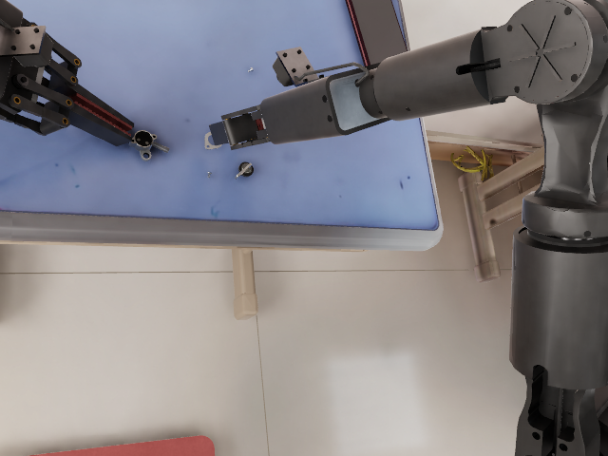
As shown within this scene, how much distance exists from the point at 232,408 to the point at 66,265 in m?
0.486

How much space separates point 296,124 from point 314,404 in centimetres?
106.0

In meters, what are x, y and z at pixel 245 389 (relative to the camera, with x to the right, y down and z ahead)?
(-0.135, 0.374, 1.321)

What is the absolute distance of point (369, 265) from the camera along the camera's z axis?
5.157 ft

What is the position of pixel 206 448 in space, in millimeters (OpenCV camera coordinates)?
(-205, 465, 1205)

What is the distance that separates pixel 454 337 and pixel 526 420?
123.4 centimetres

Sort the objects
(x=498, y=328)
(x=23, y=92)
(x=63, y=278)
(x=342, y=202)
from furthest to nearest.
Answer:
1. (x=498, y=328)
2. (x=63, y=278)
3. (x=342, y=202)
4. (x=23, y=92)

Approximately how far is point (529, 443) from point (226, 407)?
96.5 centimetres

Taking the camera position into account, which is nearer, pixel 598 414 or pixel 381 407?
pixel 598 414

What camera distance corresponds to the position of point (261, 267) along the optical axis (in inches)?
56.58

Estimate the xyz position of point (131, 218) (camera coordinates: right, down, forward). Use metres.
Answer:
(-0.174, -0.010, 0.578)

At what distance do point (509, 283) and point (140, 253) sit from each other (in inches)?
43.88

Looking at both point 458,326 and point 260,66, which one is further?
point 458,326

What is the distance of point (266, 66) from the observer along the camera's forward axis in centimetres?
71.1

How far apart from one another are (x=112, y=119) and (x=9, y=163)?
0.104 meters

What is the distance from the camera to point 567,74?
0.307m

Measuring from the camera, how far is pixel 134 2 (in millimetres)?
662

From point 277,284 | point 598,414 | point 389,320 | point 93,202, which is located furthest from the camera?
point 389,320

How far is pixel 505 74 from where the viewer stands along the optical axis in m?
0.336

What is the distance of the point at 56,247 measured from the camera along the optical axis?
1251 millimetres

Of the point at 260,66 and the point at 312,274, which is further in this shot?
the point at 312,274

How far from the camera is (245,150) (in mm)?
659

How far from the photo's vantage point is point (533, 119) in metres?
1.620
